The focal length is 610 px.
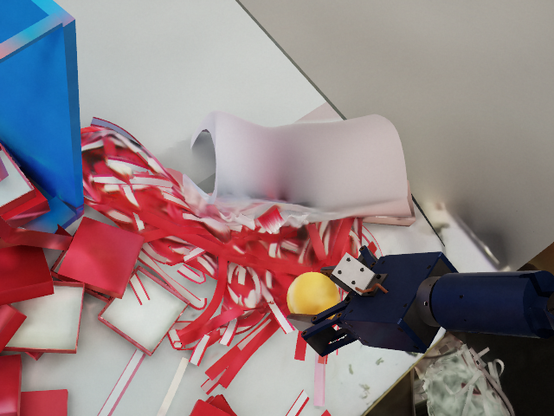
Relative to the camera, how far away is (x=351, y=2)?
1220 millimetres

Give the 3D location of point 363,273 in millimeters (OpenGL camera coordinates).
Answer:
(83, -62, -579)

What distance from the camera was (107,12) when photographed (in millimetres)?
1056

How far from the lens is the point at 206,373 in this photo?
33.22 inches

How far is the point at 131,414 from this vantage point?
2.628 feet

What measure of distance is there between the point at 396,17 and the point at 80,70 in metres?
0.63

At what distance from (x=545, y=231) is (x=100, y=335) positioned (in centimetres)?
78.8

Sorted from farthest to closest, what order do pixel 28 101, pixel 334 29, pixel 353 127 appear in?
pixel 334 29 > pixel 353 127 > pixel 28 101

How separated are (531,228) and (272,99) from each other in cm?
52.0

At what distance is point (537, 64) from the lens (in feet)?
4.22

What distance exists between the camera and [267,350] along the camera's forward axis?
0.88m

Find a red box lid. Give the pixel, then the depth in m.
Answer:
(105, 246), 0.840 m

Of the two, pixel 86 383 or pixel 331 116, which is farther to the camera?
pixel 331 116

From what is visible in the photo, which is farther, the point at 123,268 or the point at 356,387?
the point at 356,387

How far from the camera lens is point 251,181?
0.79m

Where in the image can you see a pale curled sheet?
(373,176)

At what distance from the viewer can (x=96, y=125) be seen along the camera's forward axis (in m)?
0.94

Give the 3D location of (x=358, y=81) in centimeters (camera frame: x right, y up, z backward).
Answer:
(15.3, 23.7, -114.0)

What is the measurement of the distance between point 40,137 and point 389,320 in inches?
19.16
